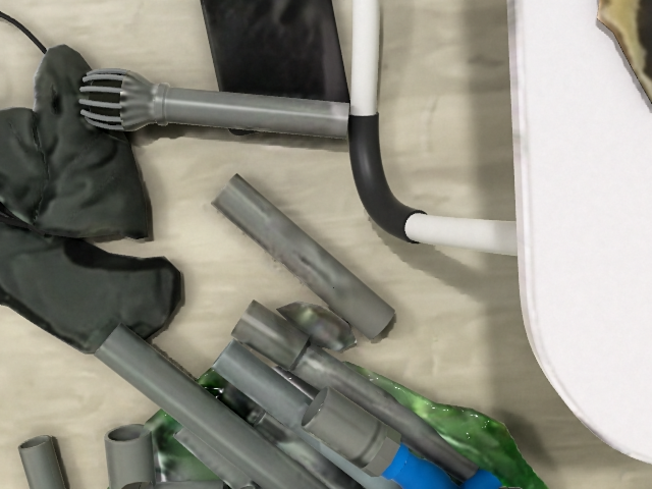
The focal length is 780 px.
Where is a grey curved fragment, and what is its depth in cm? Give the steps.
Location: (337, 334)
Endpoints: (290, 303), (347, 346)
Size in pixels = sqrt((347 - 290)**2 + (346 - 303)**2) = 71 px
True size ~ 4.5 cm
Distance = focal length * true size / size in pixels = 780 * 4.5 / 71 = 49.4 cm
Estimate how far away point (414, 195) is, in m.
0.489
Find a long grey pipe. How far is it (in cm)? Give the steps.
Location: (193, 406)
Endpoints: (198, 437), (224, 404)
Size in pixels = sqrt((224 - 198)**2 + (437 - 404)**2) = 42 px
True size ~ 2.5 cm
Distance = focal length * true size / size in pixels = 780 * 2.5 / 42 = 46.4 cm
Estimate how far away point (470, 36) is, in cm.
47.2
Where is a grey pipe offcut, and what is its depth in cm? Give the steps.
Location: (293, 342)
Endpoints: (241, 316), (478, 467)
Size in pixels = sqrt((478 - 241)**2 + (467 - 316)**2) = 281 px
True size ~ 17.9 cm
Distance = focal length * true size / size in pixels = 780 * 17.9 / 281 = 49.7 cm
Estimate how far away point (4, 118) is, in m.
0.465
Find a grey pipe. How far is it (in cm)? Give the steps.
Location: (303, 265)
Endpoints: (222, 187), (384, 327)
Size in pixels = sqrt((384 - 222)**2 + (327 - 187)**2) = 214 px
True size ~ 13.0 cm
Distance = focal length * true size / size in pixels = 780 * 13.0 / 214 = 47.4 cm
